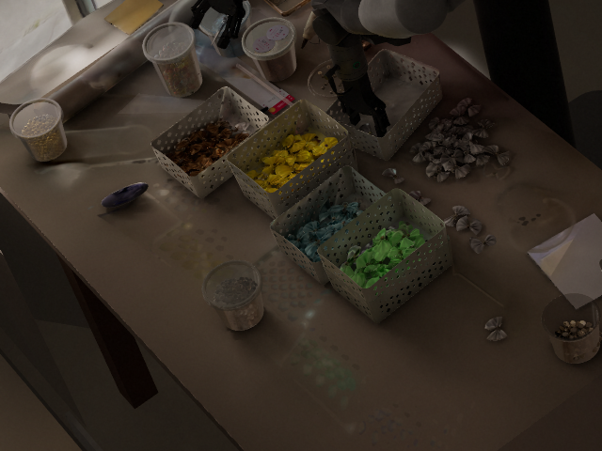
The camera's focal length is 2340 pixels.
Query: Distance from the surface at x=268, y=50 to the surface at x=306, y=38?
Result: 10 cm
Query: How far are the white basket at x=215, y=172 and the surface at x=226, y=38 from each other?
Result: 23 cm
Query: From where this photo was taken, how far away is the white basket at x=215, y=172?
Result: 407 cm
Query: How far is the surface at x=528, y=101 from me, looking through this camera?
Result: 421 cm
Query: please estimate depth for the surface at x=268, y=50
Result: 418 cm
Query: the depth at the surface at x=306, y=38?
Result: 425 cm
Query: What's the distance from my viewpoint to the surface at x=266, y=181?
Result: 402 cm
